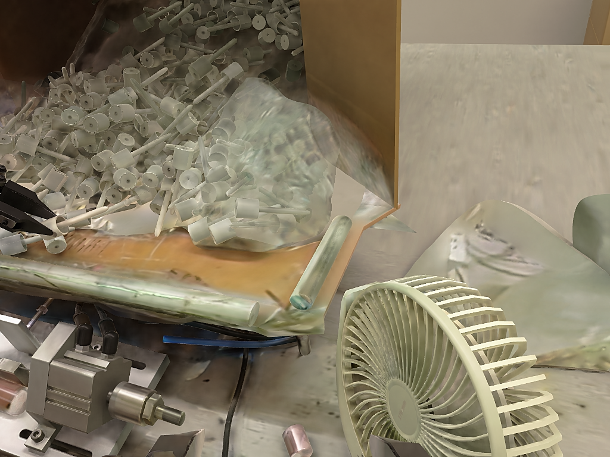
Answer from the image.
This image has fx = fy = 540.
- How far do I shift left or right to line up with the cream fan at (403,382) (cm)?
- 7.6 centimetres right
- How far do I shift left or right to line up with the small copper cylinder at (293,435) (cm)?
- 1.2 centimetres right
- How far do I shift left or right to line up with the point at (332,435) (cm)?
- 4.7 centimetres right
- How far do I shift left or right to line up with the point at (294,299) (cm)?
- 1.1 centimetres right
